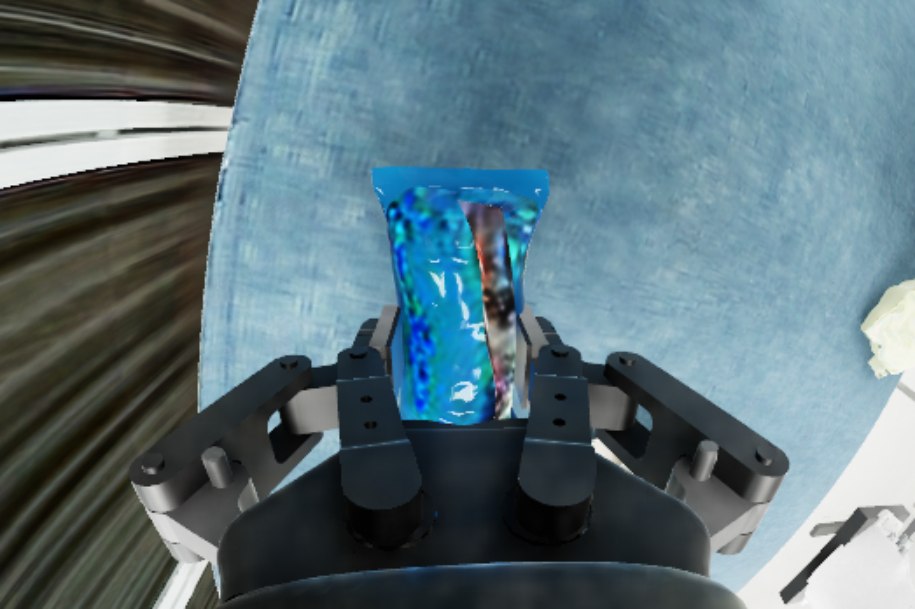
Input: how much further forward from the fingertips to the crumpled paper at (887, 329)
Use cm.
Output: Approx. 4.3 centimetres.
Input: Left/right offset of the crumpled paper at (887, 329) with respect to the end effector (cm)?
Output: 33.4 centimetres to the right.
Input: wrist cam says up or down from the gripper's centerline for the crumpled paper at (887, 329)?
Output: Down.
